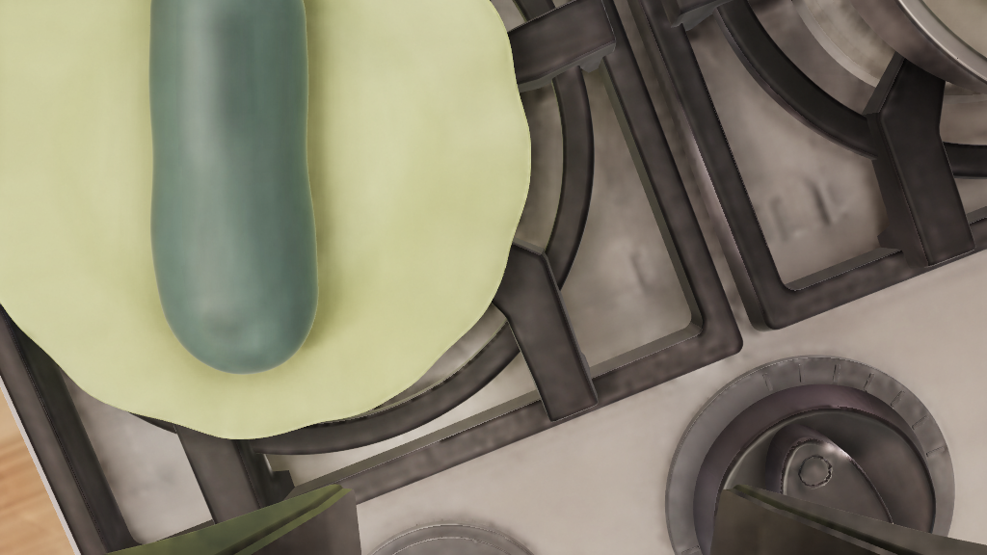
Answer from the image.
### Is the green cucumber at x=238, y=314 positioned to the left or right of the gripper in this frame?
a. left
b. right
a. left

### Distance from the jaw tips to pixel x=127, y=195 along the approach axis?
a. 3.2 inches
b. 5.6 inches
a. 3.2 inches

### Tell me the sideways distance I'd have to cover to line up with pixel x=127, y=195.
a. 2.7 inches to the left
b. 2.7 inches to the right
a. 2.7 inches to the left

